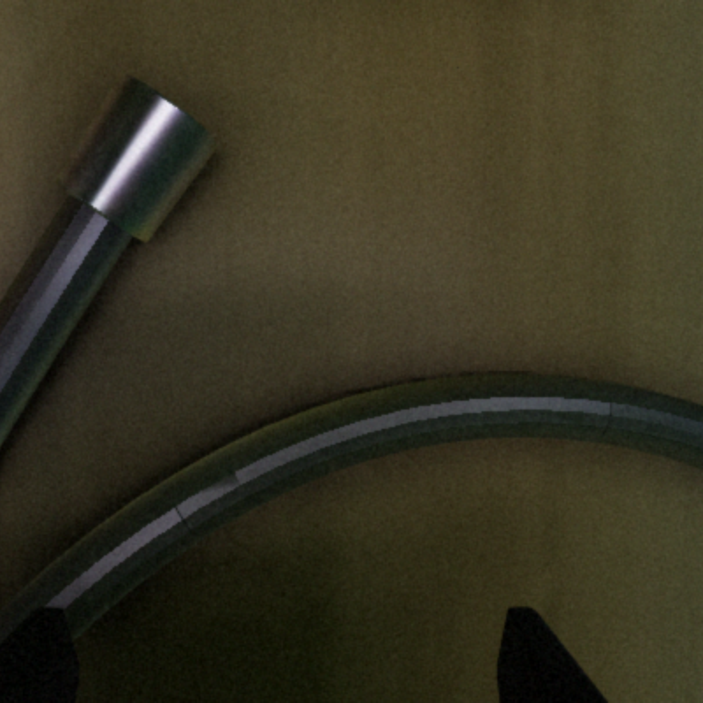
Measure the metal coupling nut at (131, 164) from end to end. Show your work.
True size ≈ 2.5 cm
Edges: (99, 214), (173, 102)
Size in pixels = sqrt((173 - 99)^2 + (214 - 102)^2) = 134 px
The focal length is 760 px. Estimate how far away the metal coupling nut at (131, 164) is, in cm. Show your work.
Depth = focal length * true size / size in pixels = 760 * 2.5 / 134 = 14.2 cm
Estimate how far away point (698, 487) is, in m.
0.193
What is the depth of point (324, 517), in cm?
17.6
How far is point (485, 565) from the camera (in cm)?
18.4
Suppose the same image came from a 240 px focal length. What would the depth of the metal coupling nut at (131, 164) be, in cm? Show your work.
Depth = focal length * true size / size in pixels = 240 * 2.5 / 134 = 4.5 cm
